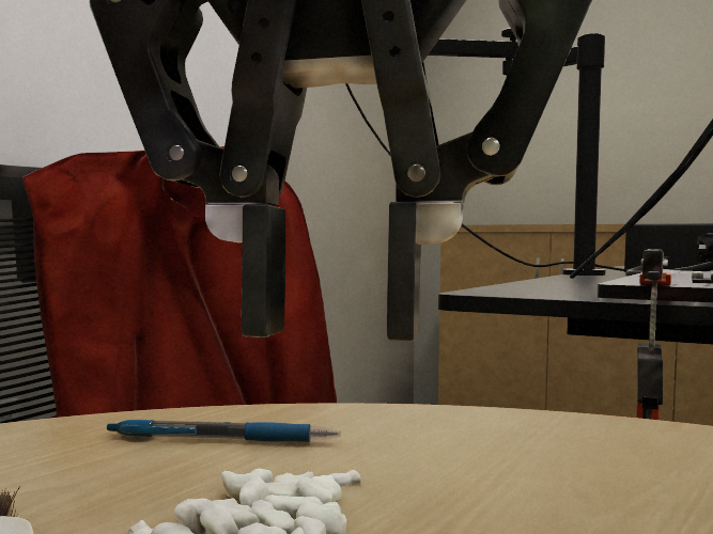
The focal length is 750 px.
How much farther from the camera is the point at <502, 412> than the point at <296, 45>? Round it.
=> 0.33 m
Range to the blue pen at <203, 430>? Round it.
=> 0.45 m
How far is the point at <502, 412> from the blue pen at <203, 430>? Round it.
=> 0.22 m
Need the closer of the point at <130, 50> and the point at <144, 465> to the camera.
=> the point at <130, 50>
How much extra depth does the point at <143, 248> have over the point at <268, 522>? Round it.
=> 0.42 m
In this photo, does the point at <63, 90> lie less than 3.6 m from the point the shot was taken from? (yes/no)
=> yes
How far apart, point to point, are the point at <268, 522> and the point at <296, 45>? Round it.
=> 0.19 m
